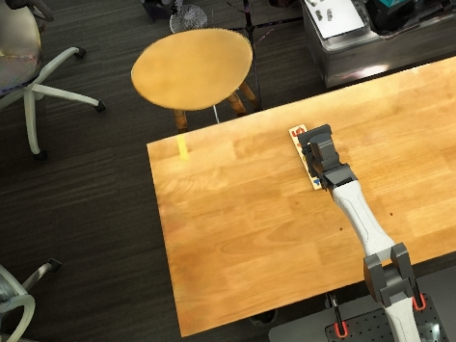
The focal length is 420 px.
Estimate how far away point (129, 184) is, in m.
2.149
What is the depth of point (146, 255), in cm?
201.0
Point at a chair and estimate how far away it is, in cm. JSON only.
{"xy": [17, 46], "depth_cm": 180.2}
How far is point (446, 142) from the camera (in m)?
1.344
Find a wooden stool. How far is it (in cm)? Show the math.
Location: (220, 66)
Endpoints: (139, 94), (251, 62)
Size in the image = √((251 − 139)² + (94 − 62)²) = 116 px
Real size ≈ 38.4 cm
Distance = focal length × real size ÷ size in the image = 420 × 38.4 ÷ 116 = 139.0 cm
